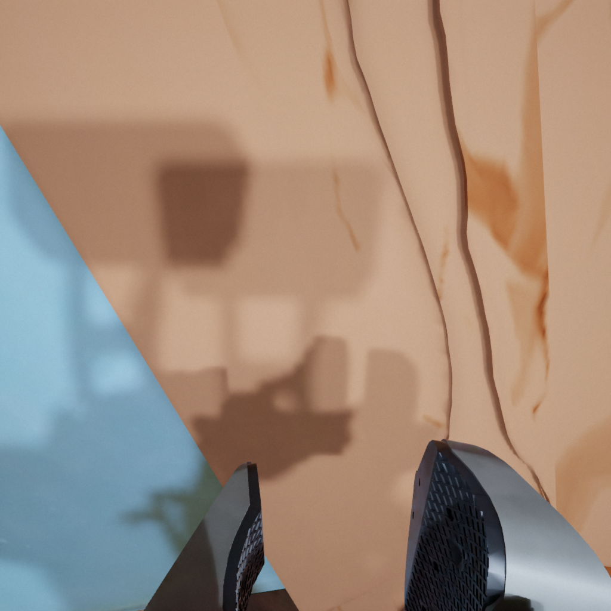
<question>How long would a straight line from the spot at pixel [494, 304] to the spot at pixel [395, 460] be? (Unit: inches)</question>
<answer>3.6 inches</answer>
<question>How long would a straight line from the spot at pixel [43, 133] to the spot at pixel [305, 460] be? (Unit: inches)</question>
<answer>6.7 inches</answer>
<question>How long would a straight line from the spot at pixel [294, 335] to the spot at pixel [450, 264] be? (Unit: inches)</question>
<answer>2.6 inches</answer>
